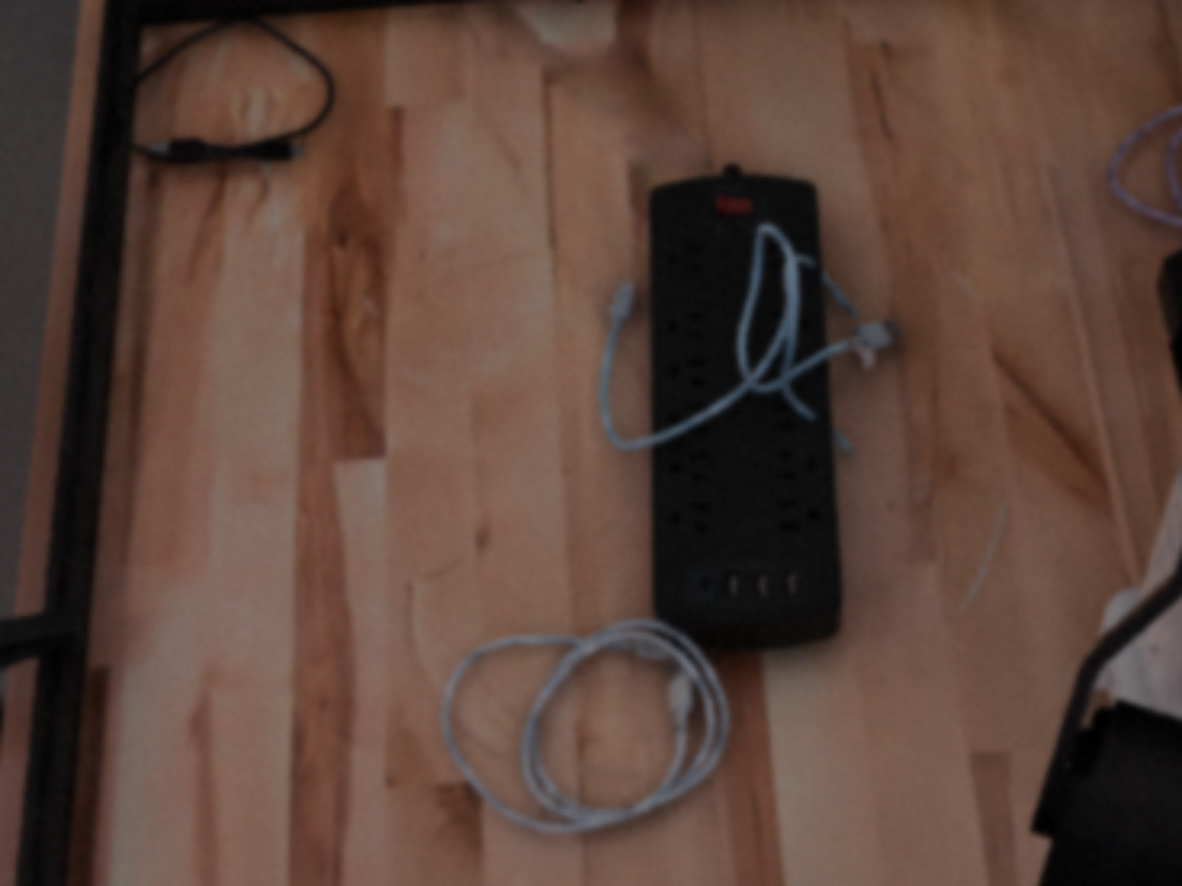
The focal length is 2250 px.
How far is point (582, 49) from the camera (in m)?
1.339
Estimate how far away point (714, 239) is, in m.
1.212
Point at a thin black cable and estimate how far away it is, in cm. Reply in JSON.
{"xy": [171, 149], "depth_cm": 130.4}
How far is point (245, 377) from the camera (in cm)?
121.9
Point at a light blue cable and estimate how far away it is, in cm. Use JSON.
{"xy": [872, 338], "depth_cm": 118.2}
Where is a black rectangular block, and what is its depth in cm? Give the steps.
Pixel: (733, 515)
Edges: (652, 513), (837, 501)
Size in pixels = sqrt((837 - 652)**2 + (513 - 501)**2) = 185 px
True size ~ 9.2 cm
Distance = focal length * true size / size in pixels = 2250 * 9.2 / 185 = 111.9 cm
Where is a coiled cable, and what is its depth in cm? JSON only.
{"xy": [660, 646], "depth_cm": 110.1}
